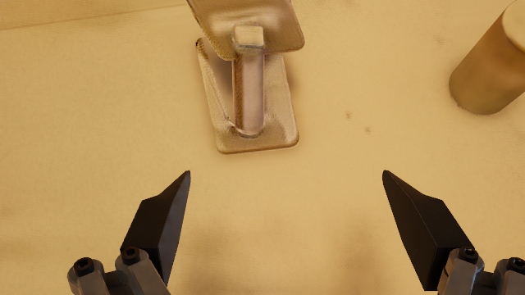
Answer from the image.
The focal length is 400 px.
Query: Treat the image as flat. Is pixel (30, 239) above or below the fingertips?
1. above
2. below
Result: 2
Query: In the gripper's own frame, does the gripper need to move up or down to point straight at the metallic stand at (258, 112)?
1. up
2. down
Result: 2
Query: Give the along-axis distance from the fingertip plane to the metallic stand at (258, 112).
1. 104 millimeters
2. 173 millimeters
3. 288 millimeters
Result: 1
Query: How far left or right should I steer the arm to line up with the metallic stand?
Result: left: 14 millimeters
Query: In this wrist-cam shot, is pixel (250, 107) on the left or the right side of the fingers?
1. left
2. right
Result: 1
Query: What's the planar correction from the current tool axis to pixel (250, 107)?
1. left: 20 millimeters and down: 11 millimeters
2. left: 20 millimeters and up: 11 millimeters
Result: 1
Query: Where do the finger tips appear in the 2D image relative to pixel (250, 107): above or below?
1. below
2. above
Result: 1
